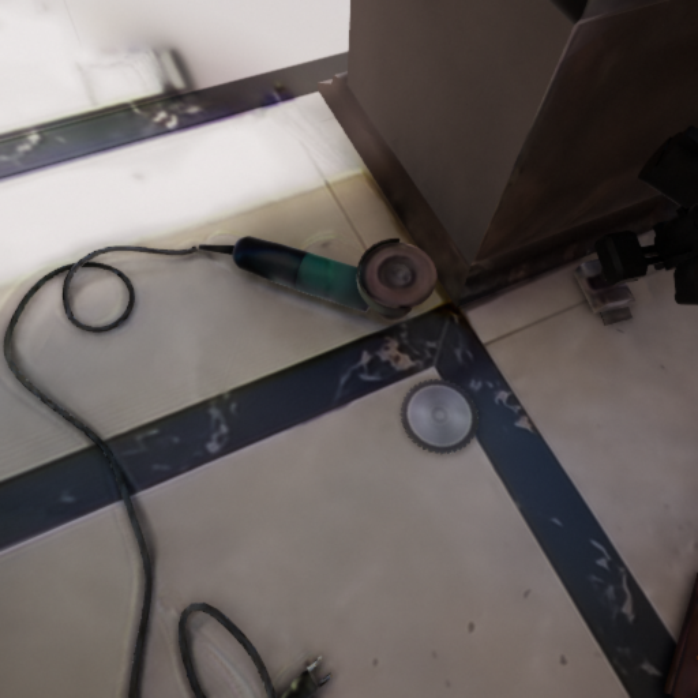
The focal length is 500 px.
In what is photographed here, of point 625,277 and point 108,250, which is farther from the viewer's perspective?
point 108,250

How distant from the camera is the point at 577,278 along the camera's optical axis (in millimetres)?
807

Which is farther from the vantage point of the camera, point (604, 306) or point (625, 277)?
point (604, 306)

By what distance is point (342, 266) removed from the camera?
2.399 feet

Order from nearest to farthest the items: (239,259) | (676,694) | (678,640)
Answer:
(676,694) → (678,640) → (239,259)

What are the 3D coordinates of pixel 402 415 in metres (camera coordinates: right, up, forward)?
(0.074, -0.091, 0.694)

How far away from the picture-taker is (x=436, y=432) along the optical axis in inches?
26.95

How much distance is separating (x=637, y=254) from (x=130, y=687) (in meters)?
0.762

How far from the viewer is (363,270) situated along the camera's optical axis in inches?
26.86

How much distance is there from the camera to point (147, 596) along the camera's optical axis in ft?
1.897

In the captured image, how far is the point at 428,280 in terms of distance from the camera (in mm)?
678

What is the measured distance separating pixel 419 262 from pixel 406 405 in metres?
0.199

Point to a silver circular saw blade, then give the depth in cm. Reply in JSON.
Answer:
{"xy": [449, 417], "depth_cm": 69.5}

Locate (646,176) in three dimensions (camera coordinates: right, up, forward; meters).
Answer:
(0.323, 0.187, 0.545)

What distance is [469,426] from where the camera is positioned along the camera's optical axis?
27.19 inches

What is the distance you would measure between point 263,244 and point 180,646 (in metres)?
0.526

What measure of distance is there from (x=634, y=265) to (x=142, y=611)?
2.323 feet

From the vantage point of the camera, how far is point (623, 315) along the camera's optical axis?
2.561 ft

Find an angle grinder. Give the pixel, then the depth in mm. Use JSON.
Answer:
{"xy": [405, 276], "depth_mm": 676}

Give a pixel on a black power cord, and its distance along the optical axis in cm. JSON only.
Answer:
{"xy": [79, 325], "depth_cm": 73.0}
